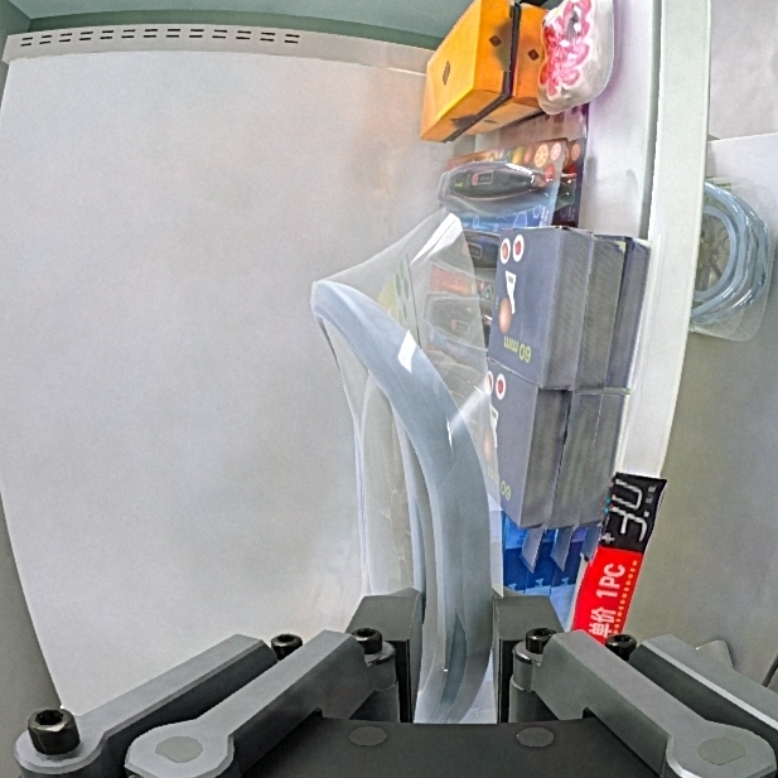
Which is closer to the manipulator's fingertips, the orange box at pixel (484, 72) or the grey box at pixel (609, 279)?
grey box
